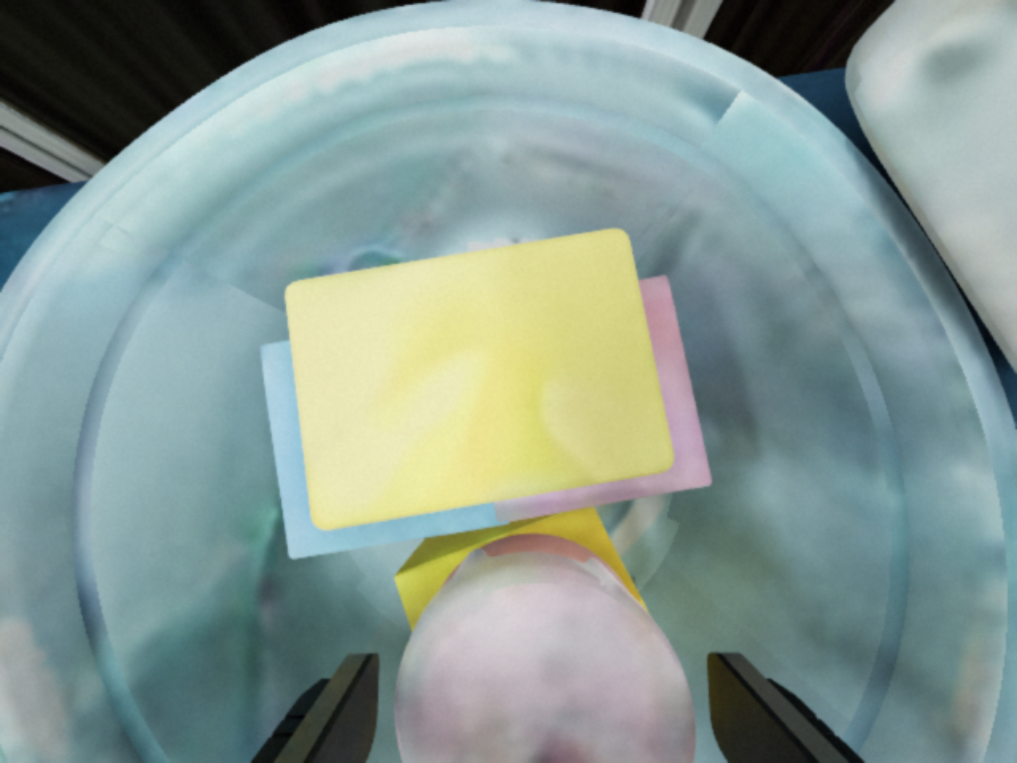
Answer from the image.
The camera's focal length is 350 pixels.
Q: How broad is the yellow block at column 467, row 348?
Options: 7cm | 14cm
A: 7cm
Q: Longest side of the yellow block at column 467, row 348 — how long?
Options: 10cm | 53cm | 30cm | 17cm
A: 10cm
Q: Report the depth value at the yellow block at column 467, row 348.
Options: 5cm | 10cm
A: 10cm
